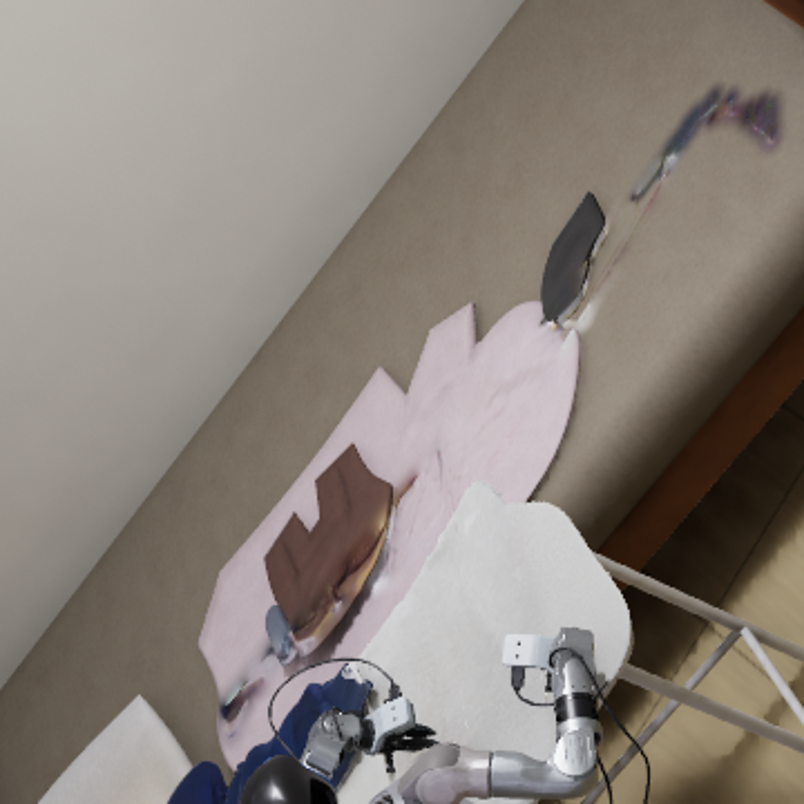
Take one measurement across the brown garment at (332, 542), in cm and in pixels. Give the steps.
Actual span ≈ 32.5 cm
Opposite edges: (284, 616), (377, 477)
Apparent span = √((377 − 284)² + (616 − 477)²) = 167 px
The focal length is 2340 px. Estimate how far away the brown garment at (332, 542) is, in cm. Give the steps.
Distance from the camera = focal length × actual span / apparent span = 2340 × 32.5 / 167 = 455.4 cm
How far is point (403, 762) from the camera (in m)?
3.850
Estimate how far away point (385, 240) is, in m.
4.836
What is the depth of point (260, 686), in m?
4.539
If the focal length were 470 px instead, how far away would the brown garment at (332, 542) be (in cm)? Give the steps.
Distance from the camera = focal length × actual span / apparent span = 470 × 32.5 / 167 = 91.5 cm
